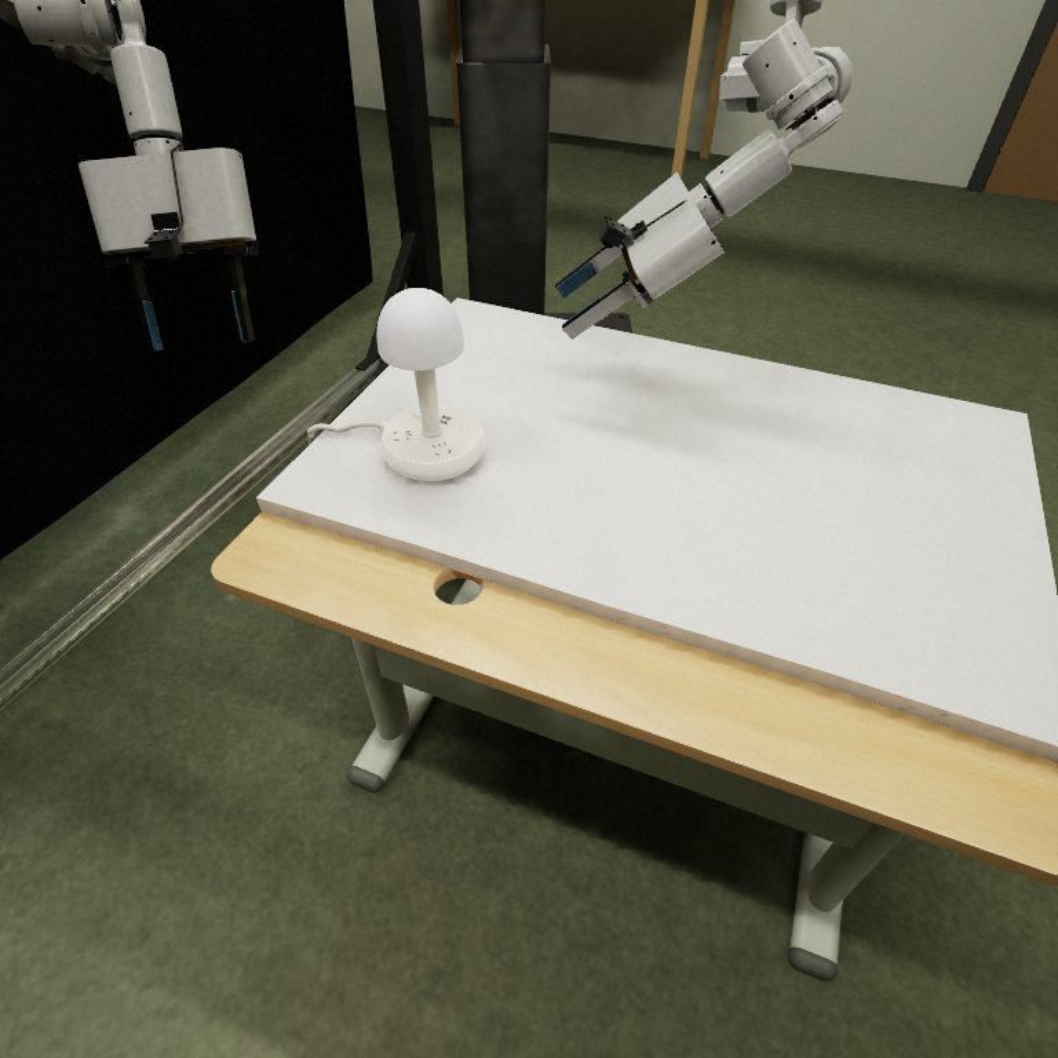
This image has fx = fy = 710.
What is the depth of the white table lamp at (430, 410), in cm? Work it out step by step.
Real size ~ 20.2 cm
Endpoints: (423, 288), (435, 480)
Apparent size = sqrt((435 - 423)**2 + (480 - 288)**2) = 192 px
Depth = focal length * real size / apparent size = 710 * 20.2 / 192 = 74.7 cm
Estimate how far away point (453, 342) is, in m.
0.704
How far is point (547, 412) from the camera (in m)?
0.893
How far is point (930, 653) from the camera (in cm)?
63.7
